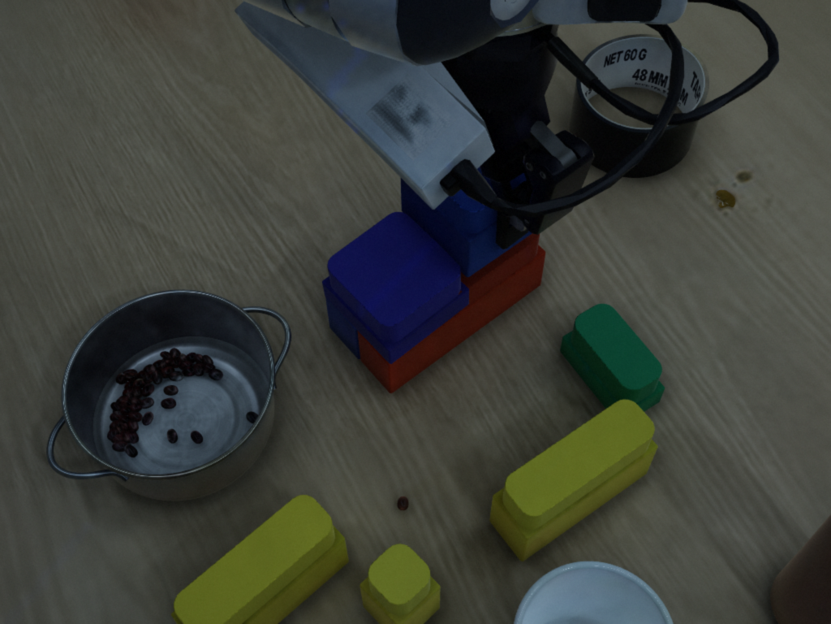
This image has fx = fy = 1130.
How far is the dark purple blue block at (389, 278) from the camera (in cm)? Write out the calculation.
True size ≈ 7.2 cm
Edges: (358, 237), (432, 332)
Size in the image = √((432 − 358)² + (332 − 237)²) = 120 px
Depth = focal length × true size ÷ size in the image = 1130 × 7.2 ÷ 120 = 67.8 cm
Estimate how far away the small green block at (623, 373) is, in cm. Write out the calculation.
True size ≈ 7.2 cm
Edges: (577, 316), (650, 407)
Size in the image = √((650 − 577)² + (407 − 316)²) = 117 px
Depth = focal length × true size ÷ size in the image = 1130 × 7.2 ÷ 117 = 69.5 cm
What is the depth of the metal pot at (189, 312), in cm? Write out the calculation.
True size ≈ 12.3 cm
Edges: (65, 367), (273, 417)
Size in the image = √((273 − 65)² + (417 − 367)²) = 214 px
Depth = focal length × true size ÷ size in the image = 1130 × 12.3 ÷ 214 = 64.9 cm
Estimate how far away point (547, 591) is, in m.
0.563
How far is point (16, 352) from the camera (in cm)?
72.0
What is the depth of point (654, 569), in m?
0.644
